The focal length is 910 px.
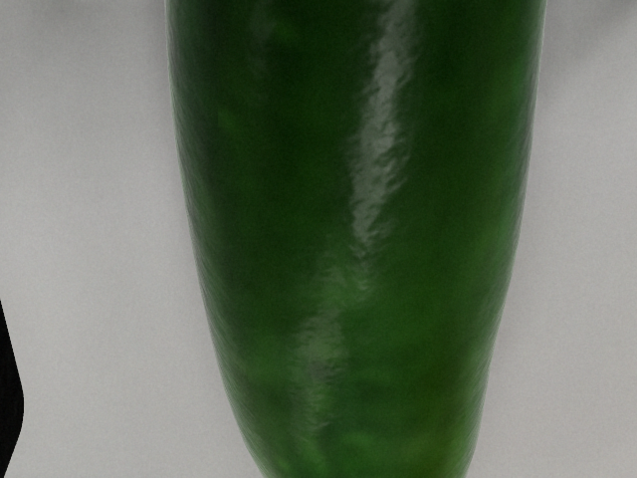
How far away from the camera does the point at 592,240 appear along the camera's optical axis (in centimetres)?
16.1

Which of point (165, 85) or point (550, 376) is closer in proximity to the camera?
point (165, 85)

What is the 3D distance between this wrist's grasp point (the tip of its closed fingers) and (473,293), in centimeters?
2.0

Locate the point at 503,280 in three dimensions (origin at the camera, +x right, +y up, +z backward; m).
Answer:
(0.025, -0.006, -0.124)

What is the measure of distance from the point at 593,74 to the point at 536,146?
0.015 metres

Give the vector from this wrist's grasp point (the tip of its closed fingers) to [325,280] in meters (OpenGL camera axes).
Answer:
(-0.005, -0.001, -0.008)

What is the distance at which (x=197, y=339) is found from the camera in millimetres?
173

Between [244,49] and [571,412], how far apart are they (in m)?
0.116

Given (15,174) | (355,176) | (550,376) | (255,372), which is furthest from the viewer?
(550,376)

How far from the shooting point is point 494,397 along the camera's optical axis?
182 millimetres

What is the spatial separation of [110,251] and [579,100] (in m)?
0.084

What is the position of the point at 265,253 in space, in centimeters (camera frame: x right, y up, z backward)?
(-0.7, -0.2, -11.5)

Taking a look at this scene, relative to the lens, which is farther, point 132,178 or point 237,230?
point 132,178

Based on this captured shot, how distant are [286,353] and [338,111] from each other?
0.125ft

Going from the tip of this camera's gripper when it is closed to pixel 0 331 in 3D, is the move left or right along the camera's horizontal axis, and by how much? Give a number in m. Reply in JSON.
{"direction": "left", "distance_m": 0.039}

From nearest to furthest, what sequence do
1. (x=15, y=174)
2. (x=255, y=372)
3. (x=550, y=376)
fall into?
(x=255, y=372) < (x=15, y=174) < (x=550, y=376)

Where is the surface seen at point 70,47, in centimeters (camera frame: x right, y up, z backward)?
(-3.8, 2.9, -14.1)

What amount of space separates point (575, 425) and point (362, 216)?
0.331 feet

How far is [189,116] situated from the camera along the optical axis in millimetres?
114

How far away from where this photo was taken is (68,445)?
190mm

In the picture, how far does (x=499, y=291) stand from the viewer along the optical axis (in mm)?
124

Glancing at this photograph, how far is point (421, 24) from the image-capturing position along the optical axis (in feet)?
0.313

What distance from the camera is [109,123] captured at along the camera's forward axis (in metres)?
0.148

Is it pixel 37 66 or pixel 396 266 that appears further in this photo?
pixel 37 66

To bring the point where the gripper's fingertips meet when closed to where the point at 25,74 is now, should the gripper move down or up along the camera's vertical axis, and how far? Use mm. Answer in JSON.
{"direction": "up", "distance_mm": 30}

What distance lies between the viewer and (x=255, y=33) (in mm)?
100

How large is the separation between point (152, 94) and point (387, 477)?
70mm
